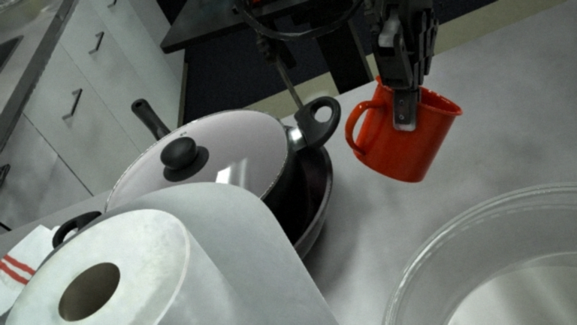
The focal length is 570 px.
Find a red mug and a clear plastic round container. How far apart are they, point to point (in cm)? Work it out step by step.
Red mug: at (394, 153), depth ≈ 54.7 cm
Clear plastic round container: at (407, 291), depth ≈ 51.6 cm
Offset across the image ≈ 12.5 cm
Depth offset = 54.7 − 51.6 = 3.1 cm
Total distance = √(offset across the image² + depth offset²) = √(12.5² + 3.1²) = 12.9 cm
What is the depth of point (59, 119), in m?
1.783
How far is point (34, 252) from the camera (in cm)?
89.5
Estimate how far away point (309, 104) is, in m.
0.707
